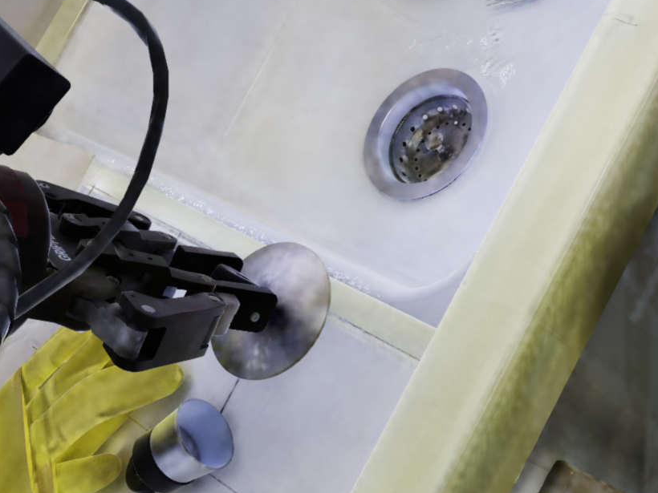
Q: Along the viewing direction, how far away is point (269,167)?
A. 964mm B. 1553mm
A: A.
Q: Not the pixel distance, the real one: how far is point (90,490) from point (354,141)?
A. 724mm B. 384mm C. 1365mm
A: B.
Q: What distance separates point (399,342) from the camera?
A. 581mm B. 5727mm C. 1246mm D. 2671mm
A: A.
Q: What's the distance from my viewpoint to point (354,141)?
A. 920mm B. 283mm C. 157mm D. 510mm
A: A.
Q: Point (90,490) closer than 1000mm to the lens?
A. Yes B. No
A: A.
